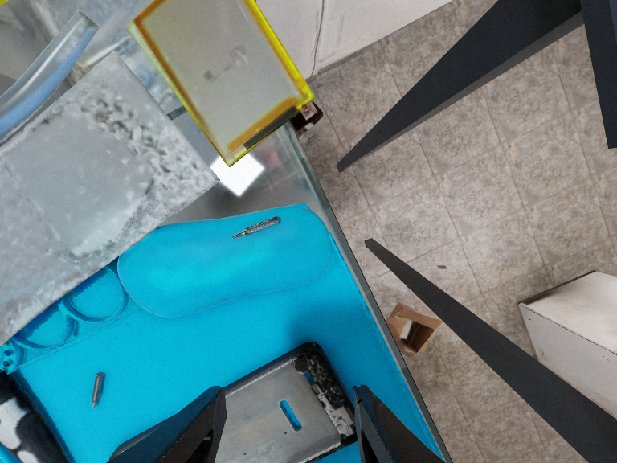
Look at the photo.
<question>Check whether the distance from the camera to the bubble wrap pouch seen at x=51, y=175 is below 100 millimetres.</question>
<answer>no</answer>
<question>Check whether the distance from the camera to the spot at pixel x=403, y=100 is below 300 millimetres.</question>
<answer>no</answer>
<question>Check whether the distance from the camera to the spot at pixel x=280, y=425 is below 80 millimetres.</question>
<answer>no</answer>
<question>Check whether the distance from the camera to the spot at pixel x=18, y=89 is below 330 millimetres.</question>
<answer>yes</answer>
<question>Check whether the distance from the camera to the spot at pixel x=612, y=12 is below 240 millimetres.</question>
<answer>yes</answer>
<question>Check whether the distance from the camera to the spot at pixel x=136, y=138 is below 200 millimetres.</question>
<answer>yes</answer>
